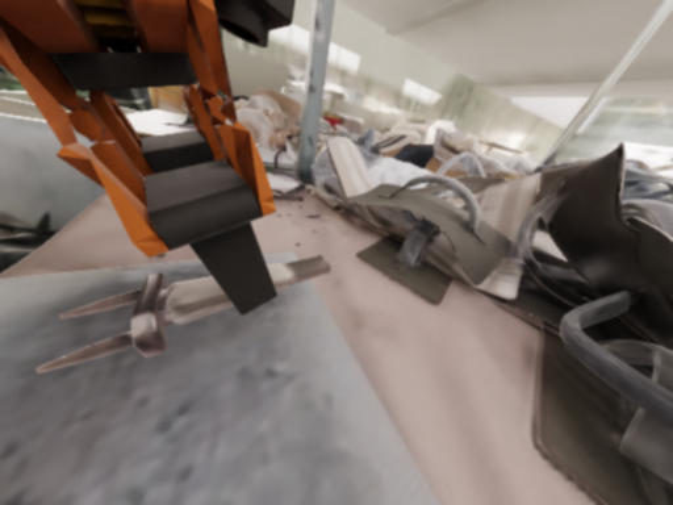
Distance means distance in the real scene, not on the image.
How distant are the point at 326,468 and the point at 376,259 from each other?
0.704 feet

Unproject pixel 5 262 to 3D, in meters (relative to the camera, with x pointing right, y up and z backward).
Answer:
(-0.956, -0.029, -0.574)

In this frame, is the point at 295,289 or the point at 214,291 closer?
the point at 214,291

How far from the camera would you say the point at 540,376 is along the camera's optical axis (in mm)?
171

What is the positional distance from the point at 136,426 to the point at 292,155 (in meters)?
0.558

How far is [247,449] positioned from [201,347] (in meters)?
0.056

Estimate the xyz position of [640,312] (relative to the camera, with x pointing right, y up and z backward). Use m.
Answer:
(0.273, -0.054, -0.178)

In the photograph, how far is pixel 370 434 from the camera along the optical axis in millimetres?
96

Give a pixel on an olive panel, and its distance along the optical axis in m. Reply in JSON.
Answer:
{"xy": [483, 242], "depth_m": 0.265}

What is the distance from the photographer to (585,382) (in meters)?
0.176

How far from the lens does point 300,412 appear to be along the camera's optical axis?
0.098m

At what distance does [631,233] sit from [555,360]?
138 mm

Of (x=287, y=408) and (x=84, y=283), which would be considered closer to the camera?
(x=287, y=408)

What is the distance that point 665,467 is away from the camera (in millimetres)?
121

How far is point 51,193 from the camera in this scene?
0.746m

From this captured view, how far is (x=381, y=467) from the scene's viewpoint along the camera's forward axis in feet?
0.288

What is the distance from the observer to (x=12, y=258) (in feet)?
1.917

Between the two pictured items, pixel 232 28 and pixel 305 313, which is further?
pixel 305 313
